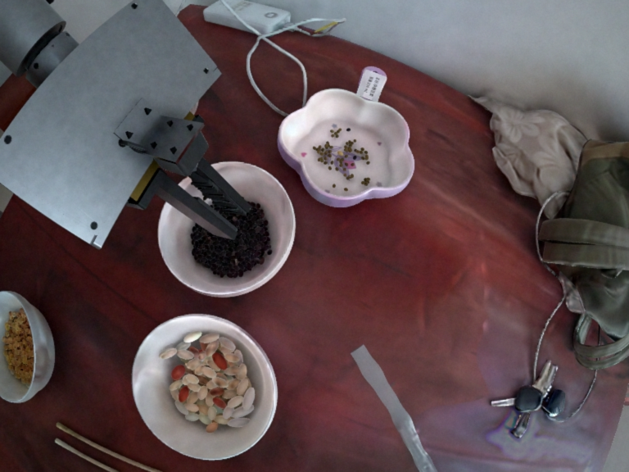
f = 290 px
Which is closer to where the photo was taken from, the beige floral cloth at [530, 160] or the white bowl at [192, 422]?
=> The white bowl
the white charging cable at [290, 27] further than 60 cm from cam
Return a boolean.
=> False
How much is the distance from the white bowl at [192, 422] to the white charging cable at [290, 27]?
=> Around 44.4 cm
